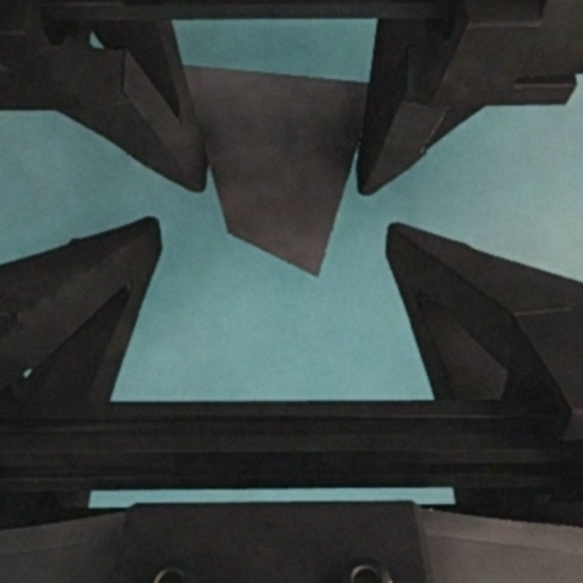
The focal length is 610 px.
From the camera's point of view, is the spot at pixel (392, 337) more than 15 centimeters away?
Yes.

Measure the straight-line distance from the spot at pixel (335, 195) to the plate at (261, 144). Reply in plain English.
~2.6 centimeters

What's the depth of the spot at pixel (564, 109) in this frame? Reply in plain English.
It's 25.0 centimeters away.

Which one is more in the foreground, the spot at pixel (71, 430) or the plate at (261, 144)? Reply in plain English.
The spot at pixel (71, 430) is closest.

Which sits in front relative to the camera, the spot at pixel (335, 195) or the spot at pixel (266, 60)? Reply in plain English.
The spot at pixel (335, 195) is the nearer one.

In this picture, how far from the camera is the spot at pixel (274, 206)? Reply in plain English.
17.4 centimeters.

